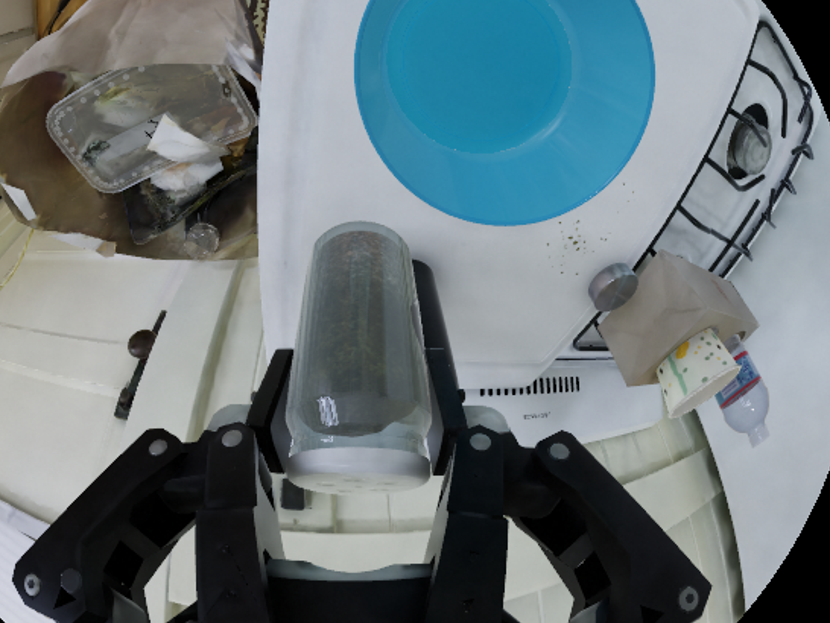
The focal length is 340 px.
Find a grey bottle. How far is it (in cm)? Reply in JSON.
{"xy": [386, 383], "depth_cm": 8.1}
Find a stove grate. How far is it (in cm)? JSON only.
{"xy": [719, 236], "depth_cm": 21.9}
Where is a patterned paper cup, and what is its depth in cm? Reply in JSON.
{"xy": [706, 368], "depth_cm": 17.8}
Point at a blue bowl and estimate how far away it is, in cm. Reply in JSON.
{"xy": [414, 60], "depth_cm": 12.3}
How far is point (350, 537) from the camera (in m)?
0.280
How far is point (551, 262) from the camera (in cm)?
21.6
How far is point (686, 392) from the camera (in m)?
0.189
